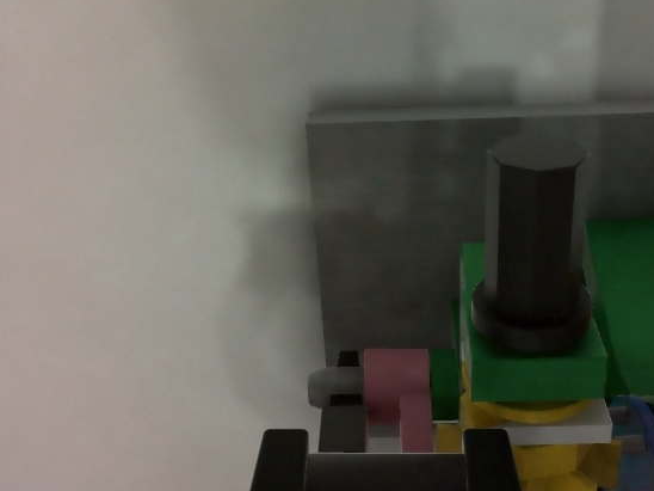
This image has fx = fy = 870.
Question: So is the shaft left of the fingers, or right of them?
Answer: right

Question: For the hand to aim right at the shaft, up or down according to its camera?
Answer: up

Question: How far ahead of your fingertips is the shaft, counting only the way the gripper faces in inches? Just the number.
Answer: 0.9

